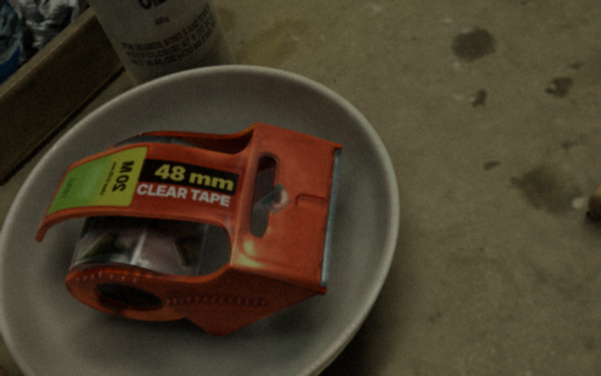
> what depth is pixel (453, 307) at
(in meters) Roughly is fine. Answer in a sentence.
In camera coordinates, pixel (453, 307) has a depth of 0.25 meters.
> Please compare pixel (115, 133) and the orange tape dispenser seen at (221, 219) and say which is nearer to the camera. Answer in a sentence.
Of the orange tape dispenser seen at (221, 219) and pixel (115, 133), the one nearer the lens is the orange tape dispenser seen at (221, 219).
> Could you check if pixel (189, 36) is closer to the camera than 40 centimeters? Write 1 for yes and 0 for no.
1
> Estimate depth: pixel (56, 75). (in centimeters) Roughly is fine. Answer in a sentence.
Measured from the camera, pixel (56, 75) is 32 centimeters away.
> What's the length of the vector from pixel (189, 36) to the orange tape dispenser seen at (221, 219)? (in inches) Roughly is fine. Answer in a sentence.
The vector from pixel (189, 36) to the orange tape dispenser seen at (221, 219) has a length of 4 inches.
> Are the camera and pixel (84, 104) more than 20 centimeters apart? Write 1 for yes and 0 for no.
1
